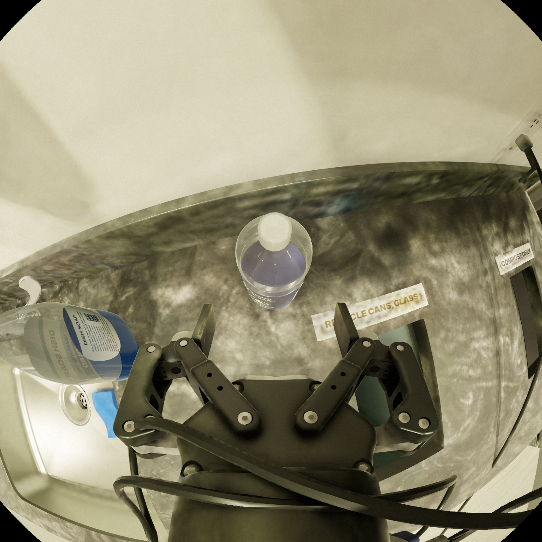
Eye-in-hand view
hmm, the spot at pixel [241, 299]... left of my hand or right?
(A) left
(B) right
(A)
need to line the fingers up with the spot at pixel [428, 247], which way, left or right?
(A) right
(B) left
(A)
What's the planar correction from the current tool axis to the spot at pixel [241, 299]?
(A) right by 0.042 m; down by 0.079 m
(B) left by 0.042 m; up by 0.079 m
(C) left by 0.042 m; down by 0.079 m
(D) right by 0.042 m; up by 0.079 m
(C)
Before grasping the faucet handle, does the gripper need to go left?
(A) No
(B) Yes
(B)
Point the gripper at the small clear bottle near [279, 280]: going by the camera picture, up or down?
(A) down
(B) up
(B)
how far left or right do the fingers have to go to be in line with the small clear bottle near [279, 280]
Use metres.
Right by 0.004 m.
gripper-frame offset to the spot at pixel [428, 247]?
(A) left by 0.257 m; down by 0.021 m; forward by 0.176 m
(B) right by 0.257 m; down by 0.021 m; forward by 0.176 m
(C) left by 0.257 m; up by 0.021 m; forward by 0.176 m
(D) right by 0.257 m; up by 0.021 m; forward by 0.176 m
(B)
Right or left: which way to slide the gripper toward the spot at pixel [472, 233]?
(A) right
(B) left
(A)
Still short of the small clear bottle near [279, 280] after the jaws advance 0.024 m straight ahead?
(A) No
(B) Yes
(A)
